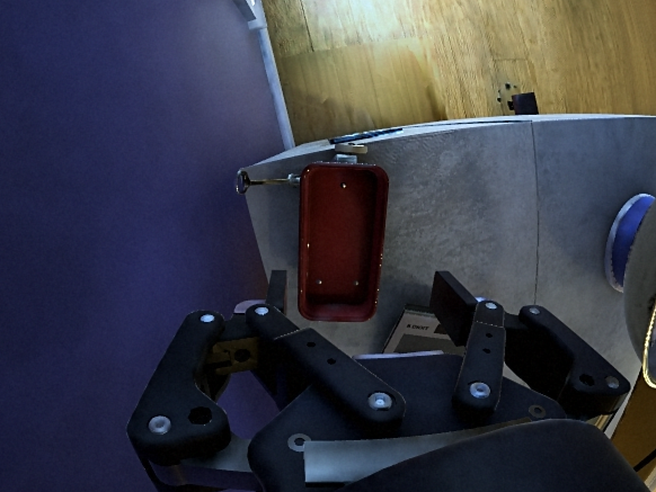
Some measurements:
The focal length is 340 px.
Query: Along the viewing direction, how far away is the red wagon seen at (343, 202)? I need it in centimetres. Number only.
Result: 21
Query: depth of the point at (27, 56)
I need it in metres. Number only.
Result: 0.08
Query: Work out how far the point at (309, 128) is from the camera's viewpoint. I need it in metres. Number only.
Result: 0.93
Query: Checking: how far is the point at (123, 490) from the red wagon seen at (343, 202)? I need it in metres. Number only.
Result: 0.19
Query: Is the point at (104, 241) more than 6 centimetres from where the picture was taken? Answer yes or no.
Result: Yes.
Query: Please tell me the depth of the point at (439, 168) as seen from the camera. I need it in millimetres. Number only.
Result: 226
